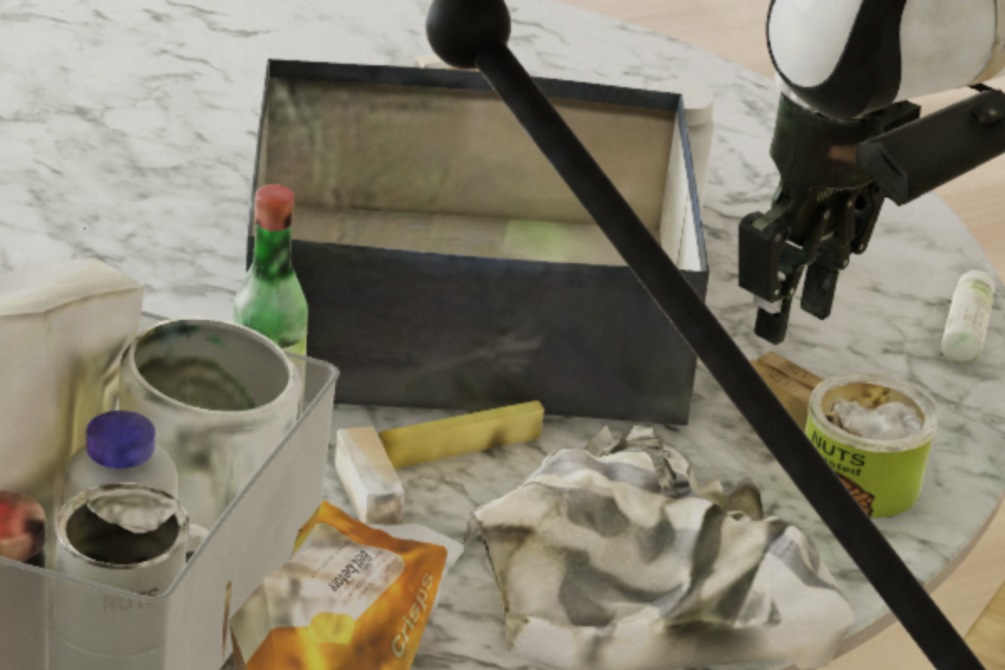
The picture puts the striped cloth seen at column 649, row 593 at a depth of 5.7 feet.
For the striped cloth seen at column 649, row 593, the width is 0.7 feet.
